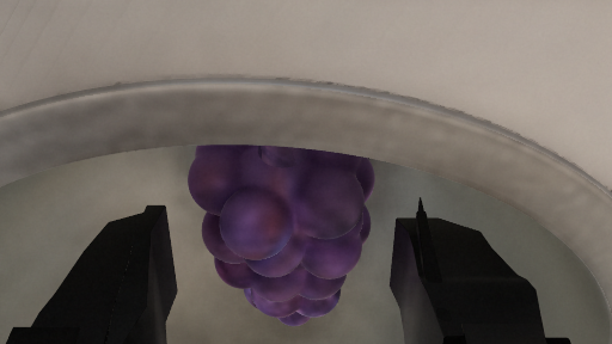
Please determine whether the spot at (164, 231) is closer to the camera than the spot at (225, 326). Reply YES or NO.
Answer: YES
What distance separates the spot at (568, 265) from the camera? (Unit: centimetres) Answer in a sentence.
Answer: The estimated depth of the spot at (568, 265) from the camera is 15.1 cm.
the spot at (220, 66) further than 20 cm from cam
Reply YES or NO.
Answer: NO
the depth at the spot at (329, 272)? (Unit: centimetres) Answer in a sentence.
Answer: The image puts the spot at (329, 272) at a depth of 16.0 cm.
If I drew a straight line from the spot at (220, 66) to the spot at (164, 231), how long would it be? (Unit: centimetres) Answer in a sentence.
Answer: In the real scene, the spot at (220, 66) and the spot at (164, 231) are separated by 5.8 cm, point to point.
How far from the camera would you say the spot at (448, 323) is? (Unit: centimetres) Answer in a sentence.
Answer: Looking through the camera, the spot at (448, 323) is about 11.4 cm away.
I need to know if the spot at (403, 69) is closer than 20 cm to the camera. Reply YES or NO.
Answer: YES
